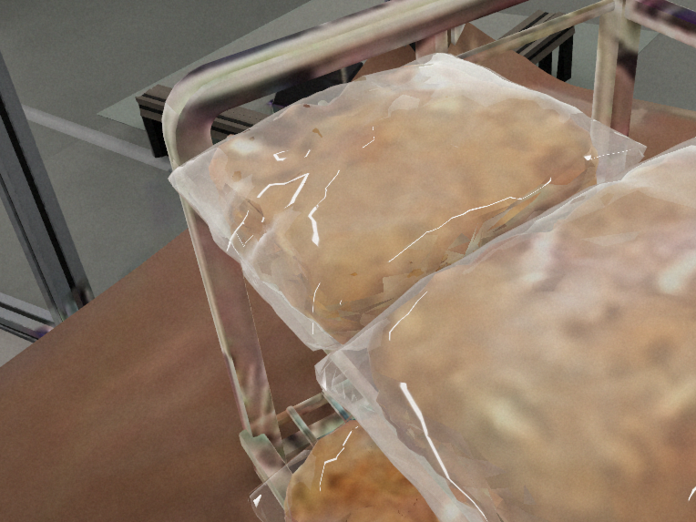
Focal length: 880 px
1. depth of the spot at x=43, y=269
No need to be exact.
Around 107 centimeters.
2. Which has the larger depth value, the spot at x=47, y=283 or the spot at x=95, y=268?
The spot at x=95, y=268.
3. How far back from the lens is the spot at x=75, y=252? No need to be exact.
Around 109 centimeters.
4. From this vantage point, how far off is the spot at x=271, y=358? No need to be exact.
Around 42 centimeters.
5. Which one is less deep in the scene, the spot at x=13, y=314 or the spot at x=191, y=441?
The spot at x=191, y=441.
